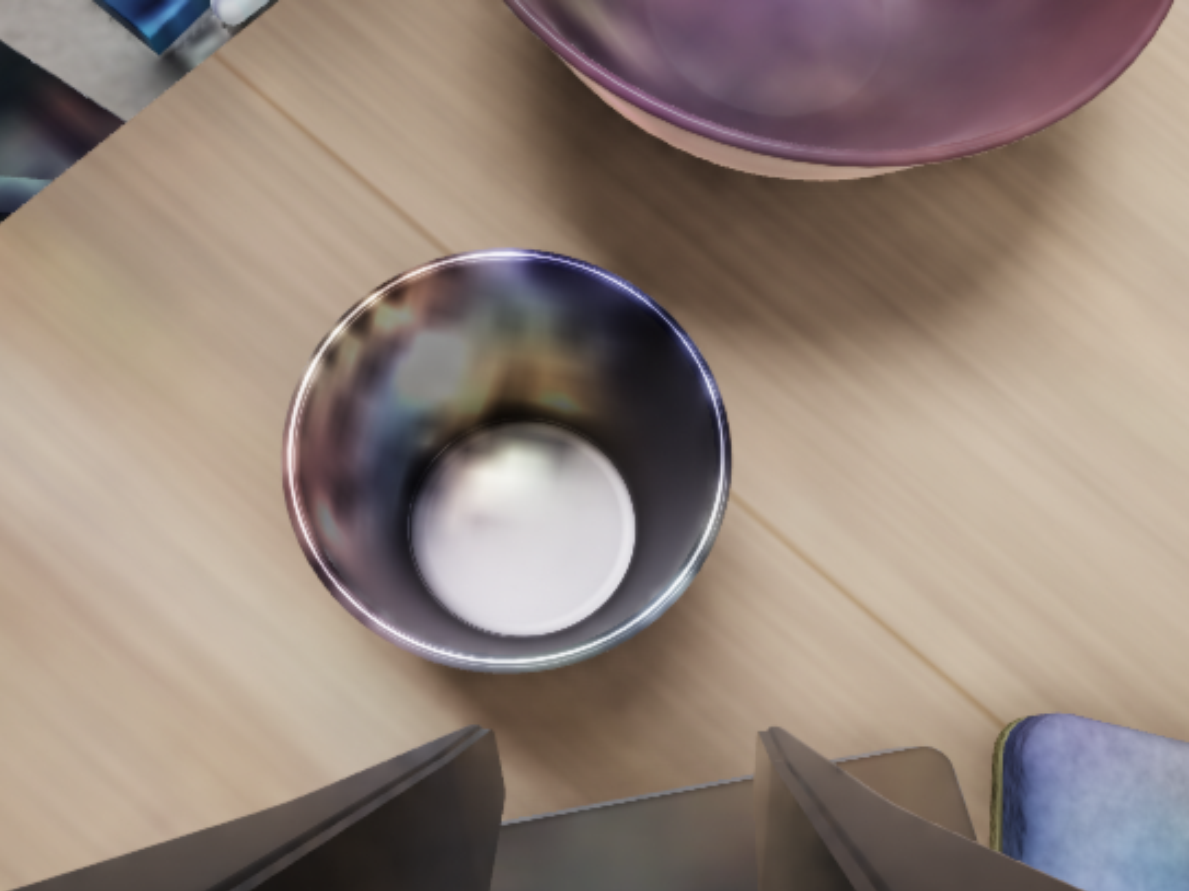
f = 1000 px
Exceeds 200mm in width: the shiny metal cup?
A. No
B. Yes
=> A. No
